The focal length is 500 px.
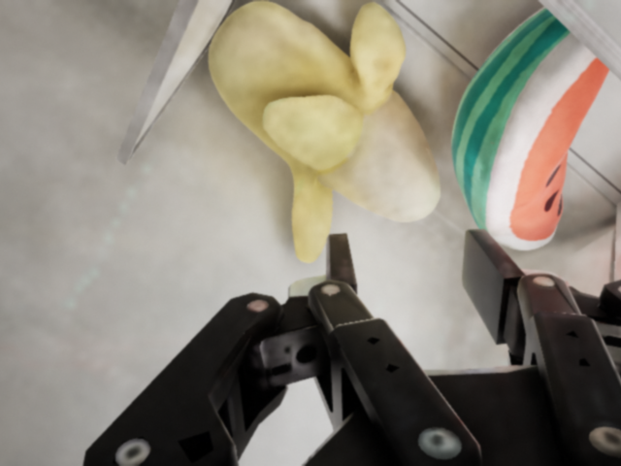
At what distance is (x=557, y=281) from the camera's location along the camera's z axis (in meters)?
0.126

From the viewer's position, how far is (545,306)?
115mm

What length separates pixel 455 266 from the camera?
1.007 ft

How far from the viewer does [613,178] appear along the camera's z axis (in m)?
0.240

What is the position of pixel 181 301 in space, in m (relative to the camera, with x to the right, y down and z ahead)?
(-0.056, 0.030, 0.218)

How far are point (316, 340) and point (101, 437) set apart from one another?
0.055m

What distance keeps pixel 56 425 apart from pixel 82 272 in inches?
2.26

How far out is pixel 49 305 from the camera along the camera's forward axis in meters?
0.193

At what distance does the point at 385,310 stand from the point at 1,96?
0.204 m

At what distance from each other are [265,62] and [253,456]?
0.164 meters

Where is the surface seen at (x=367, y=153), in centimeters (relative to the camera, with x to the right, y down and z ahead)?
(2.4, -3.4, 21.6)

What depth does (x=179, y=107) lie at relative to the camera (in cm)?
24.6

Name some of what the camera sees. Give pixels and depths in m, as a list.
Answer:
- watermelon plush toy [514,201]: 0.199 m
- banana plush toy [270,82]: 0.206 m

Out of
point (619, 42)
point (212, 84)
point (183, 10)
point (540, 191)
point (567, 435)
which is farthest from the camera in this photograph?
point (212, 84)

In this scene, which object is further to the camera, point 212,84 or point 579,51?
point 212,84

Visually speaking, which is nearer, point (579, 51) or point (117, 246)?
point (579, 51)

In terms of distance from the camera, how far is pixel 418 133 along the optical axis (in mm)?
229

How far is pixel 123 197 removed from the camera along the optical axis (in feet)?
0.720
